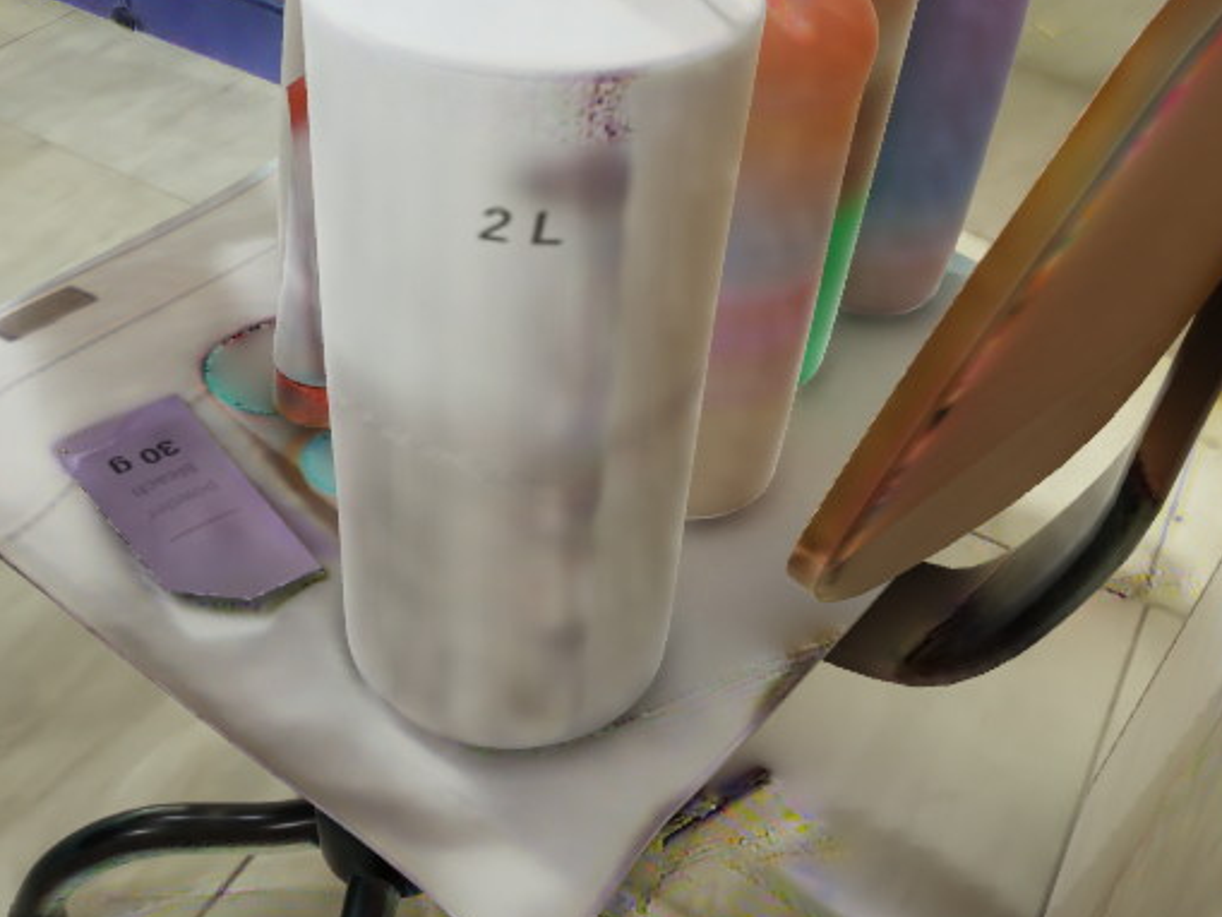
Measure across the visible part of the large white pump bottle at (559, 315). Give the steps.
Actual size ≈ 10.7 cm
Edges: (322, 315), (715, 315)
Size in pixels = 715 − 322 = 393 px
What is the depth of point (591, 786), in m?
0.457
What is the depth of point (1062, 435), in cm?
36.6
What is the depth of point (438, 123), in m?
0.335
